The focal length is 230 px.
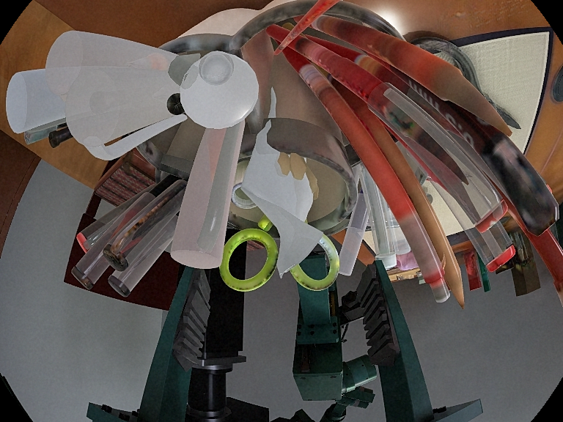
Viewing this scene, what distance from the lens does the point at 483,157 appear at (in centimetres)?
3.1

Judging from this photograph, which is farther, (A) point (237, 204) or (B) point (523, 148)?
(B) point (523, 148)

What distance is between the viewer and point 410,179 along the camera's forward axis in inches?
2.84

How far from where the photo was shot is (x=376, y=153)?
77mm

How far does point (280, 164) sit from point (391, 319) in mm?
72

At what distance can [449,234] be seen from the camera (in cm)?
41.8

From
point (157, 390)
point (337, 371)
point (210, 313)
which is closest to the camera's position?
point (157, 390)

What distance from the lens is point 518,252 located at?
45.1 cm

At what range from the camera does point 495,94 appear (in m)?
0.12

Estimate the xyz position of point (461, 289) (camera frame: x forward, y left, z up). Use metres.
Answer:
(0.062, -0.068, -0.030)

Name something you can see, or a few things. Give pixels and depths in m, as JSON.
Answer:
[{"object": "red pen", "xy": [454, 85], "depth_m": 0.030}, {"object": "wooden pencil", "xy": [402, 164], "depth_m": 0.073}]

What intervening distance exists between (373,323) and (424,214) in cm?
5.2

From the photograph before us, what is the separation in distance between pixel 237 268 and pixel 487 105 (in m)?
0.59

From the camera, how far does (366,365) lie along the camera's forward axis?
30.3 cm

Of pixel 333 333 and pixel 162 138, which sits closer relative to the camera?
pixel 162 138

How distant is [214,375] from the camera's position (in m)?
0.41

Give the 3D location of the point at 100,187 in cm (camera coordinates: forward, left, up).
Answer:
(77.9, 81.0, 10.3)

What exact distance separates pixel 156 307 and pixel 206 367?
32.66 inches
